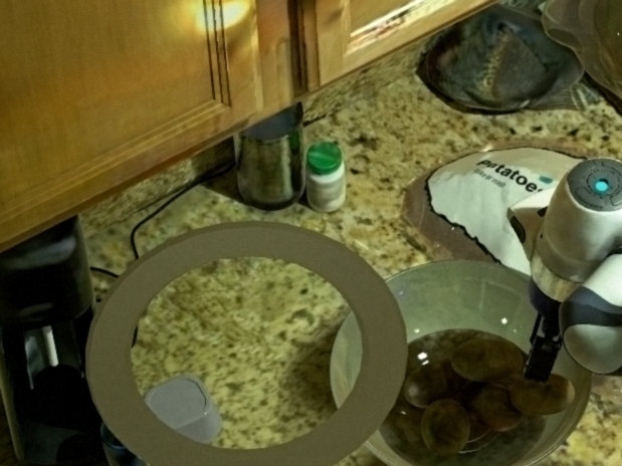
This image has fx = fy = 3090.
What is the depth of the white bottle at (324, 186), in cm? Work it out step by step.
Actual span ≈ 4.6 cm
Edge pixels: (306, 187), (345, 185)
Span in pixels = √((345 - 306)² + (187 - 185)²) = 39 px
Depth = focal length · actual span / span in pixels = 3090 · 4.6 / 39 = 364.5 cm
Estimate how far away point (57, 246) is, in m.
3.168
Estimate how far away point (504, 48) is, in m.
3.702
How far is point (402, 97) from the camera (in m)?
3.794
